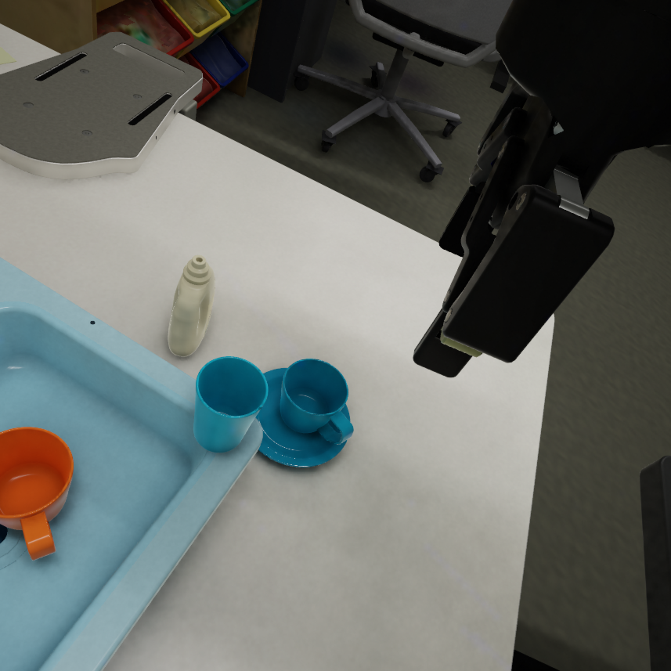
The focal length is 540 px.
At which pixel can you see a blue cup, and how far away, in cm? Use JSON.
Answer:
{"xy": [320, 391], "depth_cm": 47.9}

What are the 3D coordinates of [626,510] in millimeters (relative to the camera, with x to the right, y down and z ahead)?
(731, 439, 1357)

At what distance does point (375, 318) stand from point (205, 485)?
0.30 m

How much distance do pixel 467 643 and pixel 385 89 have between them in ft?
6.47

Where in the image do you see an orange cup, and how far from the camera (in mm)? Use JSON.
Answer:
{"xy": [32, 470], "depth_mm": 343}

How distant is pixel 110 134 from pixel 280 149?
1.33 metres

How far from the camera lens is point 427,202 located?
1939 millimetres

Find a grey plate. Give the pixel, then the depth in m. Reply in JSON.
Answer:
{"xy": [103, 113], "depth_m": 0.621}

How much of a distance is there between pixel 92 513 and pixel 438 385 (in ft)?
1.11

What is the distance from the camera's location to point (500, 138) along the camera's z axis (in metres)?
0.23

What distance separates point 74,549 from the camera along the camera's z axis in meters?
0.33

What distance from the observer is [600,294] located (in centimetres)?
191.2

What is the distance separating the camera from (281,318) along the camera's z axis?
54.1 cm

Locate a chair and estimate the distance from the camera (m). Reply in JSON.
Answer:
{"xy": [438, 24], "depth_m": 1.583}

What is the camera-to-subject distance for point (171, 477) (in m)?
0.37

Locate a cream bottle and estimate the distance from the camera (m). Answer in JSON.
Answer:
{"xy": [200, 286], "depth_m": 0.437}

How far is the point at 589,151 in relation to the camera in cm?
17.5

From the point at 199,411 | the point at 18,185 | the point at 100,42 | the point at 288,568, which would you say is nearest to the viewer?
the point at 199,411

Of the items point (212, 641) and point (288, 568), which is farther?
point (288, 568)

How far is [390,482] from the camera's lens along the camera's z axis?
463 mm

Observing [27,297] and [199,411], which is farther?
[27,297]

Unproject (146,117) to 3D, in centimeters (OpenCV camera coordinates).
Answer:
(-21.9, -25.2, 64.0)
